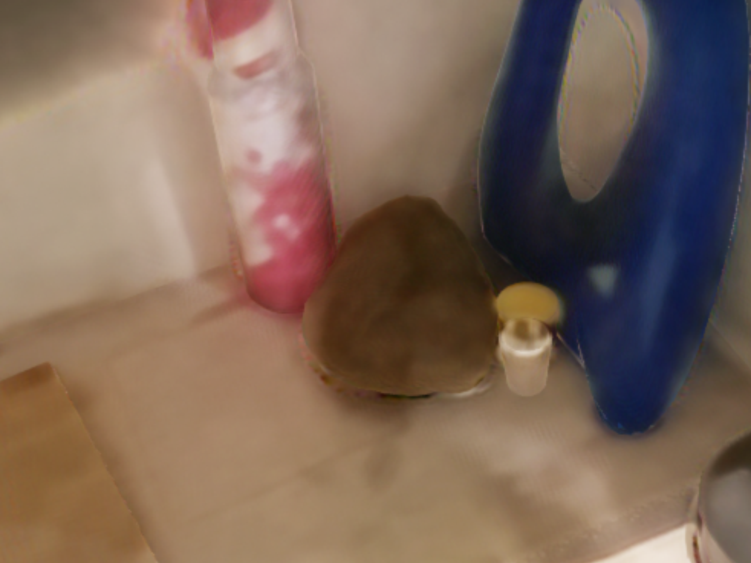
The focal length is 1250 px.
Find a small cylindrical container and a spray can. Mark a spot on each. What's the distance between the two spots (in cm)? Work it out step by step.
Small cylindrical container: at (533, 358), depth ≈ 48.7 cm
Spray can: at (279, 211), depth ≈ 51.5 cm
Difference in the image plane ≈ 11.6 cm
Depth difference = 51.5 - 48.7 = 2.8 cm
Straight-line distance = √(difference in the image plane² + depth difference²) = √(11.6² + 2.8²) = 11.9 cm
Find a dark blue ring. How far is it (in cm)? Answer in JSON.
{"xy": [618, 296], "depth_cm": 48.6}
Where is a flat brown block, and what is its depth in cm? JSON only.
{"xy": [75, 539], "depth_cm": 44.6}
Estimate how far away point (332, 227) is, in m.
0.542
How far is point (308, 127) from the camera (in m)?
0.502
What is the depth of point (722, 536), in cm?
41.5
